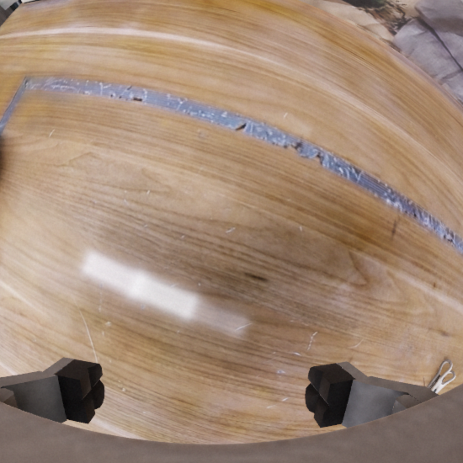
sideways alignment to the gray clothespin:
right by 0.314 m
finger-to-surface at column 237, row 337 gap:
0.150 m
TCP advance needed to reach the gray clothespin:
0.136 m
